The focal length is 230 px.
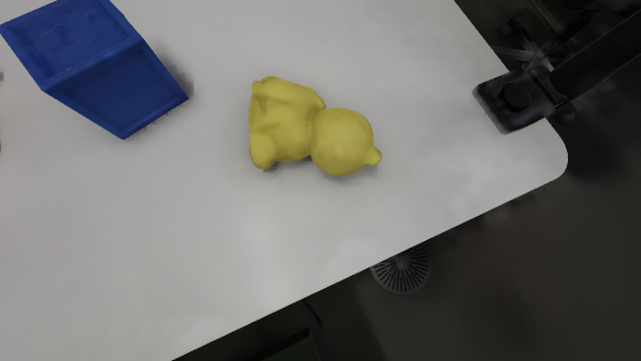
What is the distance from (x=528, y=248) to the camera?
89.7 centimetres

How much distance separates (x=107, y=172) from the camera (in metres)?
0.163

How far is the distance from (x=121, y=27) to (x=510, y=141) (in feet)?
0.898

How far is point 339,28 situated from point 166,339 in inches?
10.30

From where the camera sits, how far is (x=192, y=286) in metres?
0.144

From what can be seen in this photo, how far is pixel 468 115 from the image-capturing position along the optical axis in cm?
19.0

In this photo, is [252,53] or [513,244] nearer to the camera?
[252,53]

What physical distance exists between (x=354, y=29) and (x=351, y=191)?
0.501 ft

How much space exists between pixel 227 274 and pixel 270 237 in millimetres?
33

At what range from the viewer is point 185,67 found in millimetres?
192

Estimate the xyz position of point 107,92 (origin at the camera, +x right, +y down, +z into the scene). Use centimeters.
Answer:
(-12.5, -5.2, 14.0)

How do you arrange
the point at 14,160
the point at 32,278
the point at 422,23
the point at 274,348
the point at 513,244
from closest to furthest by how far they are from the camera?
the point at 32,278
the point at 14,160
the point at 422,23
the point at 274,348
the point at 513,244

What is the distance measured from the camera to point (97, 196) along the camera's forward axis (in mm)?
158

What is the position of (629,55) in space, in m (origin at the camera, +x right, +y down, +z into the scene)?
(0.204, -0.083, 0.149)

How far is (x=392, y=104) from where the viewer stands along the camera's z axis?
190 mm

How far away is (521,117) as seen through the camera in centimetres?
18.1

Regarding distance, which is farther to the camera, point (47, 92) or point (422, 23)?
point (422, 23)
